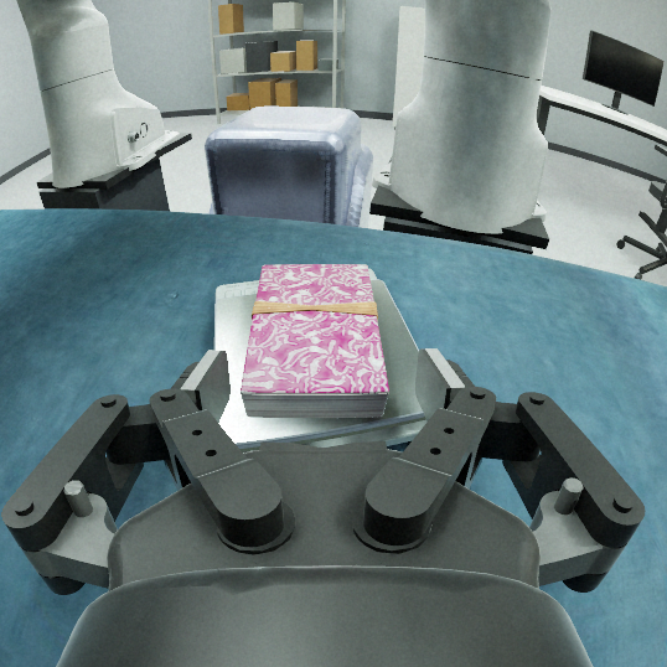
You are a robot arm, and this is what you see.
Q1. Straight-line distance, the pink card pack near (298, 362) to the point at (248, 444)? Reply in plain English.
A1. Around 4.0 centimetres, point to point.

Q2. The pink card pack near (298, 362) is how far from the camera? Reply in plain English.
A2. 15.7 centimetres from the camera.

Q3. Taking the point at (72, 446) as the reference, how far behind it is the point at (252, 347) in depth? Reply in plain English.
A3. 8.4 centimetres, approximately.

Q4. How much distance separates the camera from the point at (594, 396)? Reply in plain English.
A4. Maybe 19.0 centimetres.

